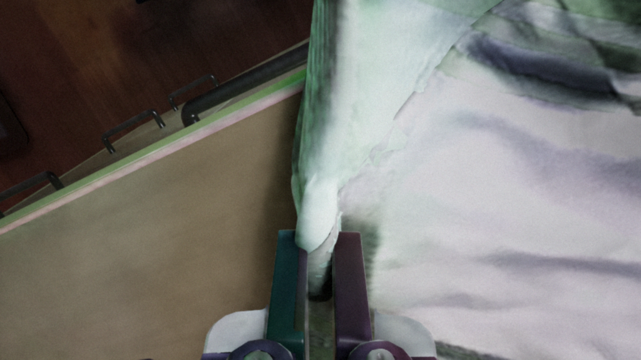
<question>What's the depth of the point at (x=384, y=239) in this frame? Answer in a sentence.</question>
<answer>The range from the camera to the point at (x=384, y=239) is 133 mm.</answer>
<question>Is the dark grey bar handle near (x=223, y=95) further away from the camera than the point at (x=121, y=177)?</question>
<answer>Yes.</answer>
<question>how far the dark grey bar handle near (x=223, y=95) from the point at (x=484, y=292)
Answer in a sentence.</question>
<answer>Measured in 3D, the distance from the dark grey bar handle near (x=223, y=95) to the point at (x=484, y=292) is 170 mm.</answer>
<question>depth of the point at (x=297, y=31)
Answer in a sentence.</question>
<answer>Looking through the camera, the point at (x=297, y=31) is about 1052 mm away.</answer>
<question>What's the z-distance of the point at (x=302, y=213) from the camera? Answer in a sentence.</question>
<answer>The distance between the camera and the point at (x=302, y=213) comes out to 116 mm.</answer>
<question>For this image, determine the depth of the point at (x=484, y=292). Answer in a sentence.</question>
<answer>The camera sees the point at (x=484, y=292) at a depth of 145 mm.</answer>
